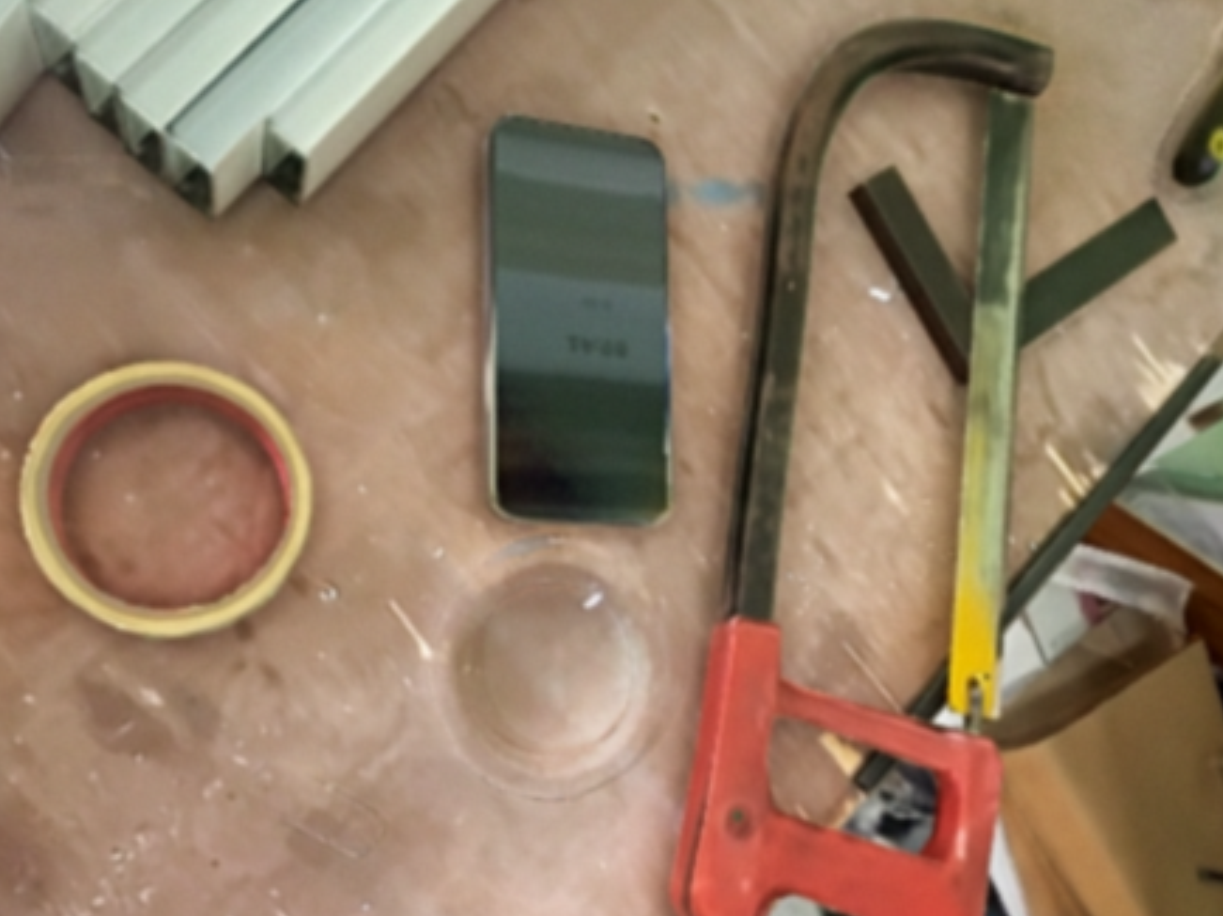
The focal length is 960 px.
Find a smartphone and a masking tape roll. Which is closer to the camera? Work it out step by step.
Smartphone: at (615, 441), depth ≈ 38.7 cm
Masking tape roll: at (80, 415), depth ≈ 31.4 cm
Comparison: 31.4 < 38.7
Closer: masking tape roll
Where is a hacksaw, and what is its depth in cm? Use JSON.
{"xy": [745, 830], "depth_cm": 37.1}
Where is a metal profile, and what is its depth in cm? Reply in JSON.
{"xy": [286, 49], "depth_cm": 33.2}
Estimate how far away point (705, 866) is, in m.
0.36
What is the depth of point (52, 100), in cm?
34.6
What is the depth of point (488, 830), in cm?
36.5
